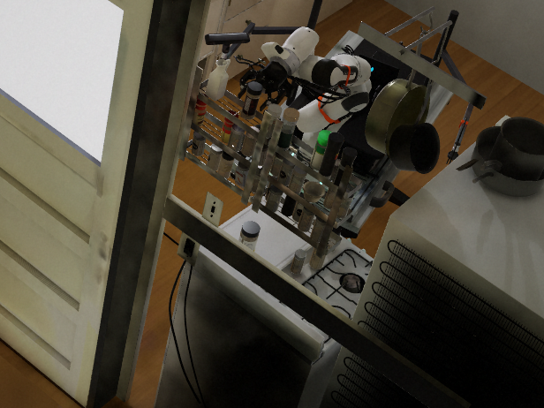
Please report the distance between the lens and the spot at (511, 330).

3.45 meters

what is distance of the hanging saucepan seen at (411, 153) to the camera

3.68 meters

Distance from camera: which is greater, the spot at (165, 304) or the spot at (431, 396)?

The spot at (165, 304)

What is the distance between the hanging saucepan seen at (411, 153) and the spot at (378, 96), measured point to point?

0.24 meters

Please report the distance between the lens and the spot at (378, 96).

3.54 meters

